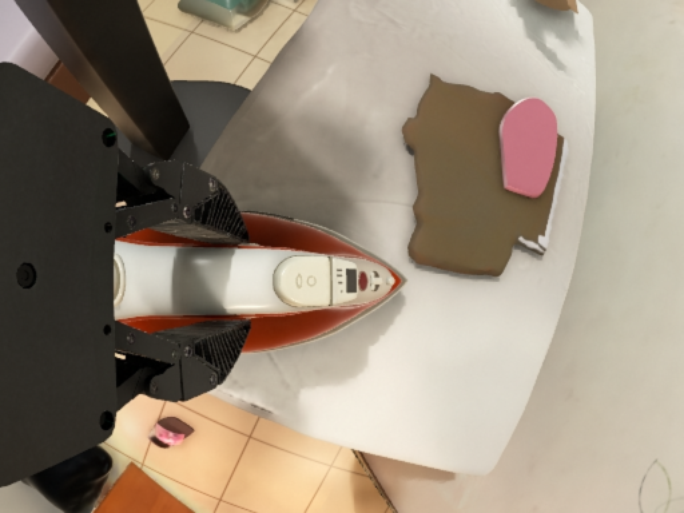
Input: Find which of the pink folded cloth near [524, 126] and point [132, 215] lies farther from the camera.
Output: the pink folded cloth near [524, 126]
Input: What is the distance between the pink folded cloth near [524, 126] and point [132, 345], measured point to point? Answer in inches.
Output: approx. 17.7 inches
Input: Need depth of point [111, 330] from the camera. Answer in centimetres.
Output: approx. 6.8 centimetres
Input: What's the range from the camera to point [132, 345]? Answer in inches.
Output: approx. 3.6 inches
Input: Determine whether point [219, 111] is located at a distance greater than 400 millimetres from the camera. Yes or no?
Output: yes
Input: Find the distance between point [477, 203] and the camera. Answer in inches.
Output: approx. 13.5 inches
